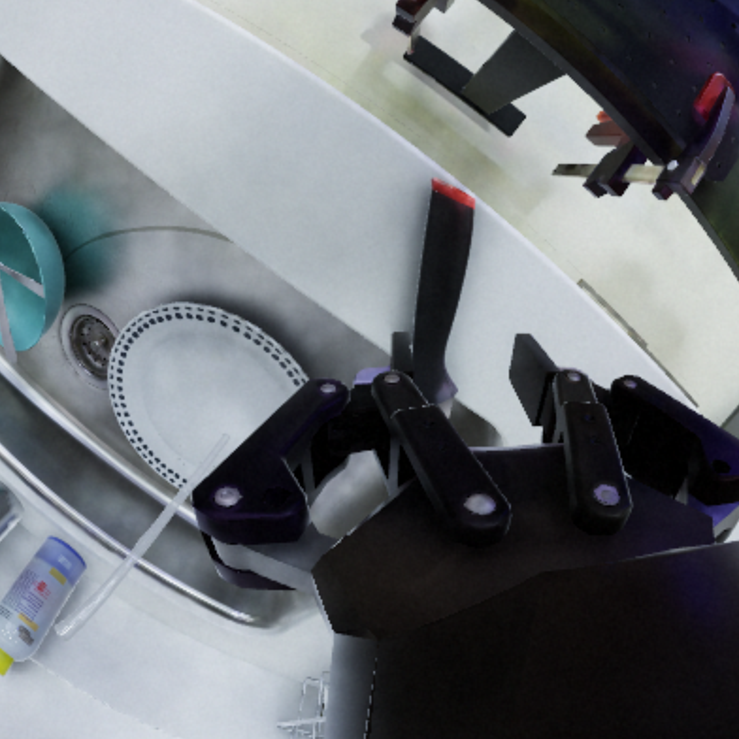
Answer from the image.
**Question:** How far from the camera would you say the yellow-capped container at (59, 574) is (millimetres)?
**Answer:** About 367mm.

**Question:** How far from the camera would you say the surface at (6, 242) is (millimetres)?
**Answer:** About 364mm.

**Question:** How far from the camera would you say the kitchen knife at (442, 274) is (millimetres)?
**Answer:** About 202mm.

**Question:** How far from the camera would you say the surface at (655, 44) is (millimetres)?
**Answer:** About 163mm.

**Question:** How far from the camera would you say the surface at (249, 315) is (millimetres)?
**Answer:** About 392mm.

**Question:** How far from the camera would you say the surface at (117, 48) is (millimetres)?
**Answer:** About 164mm.

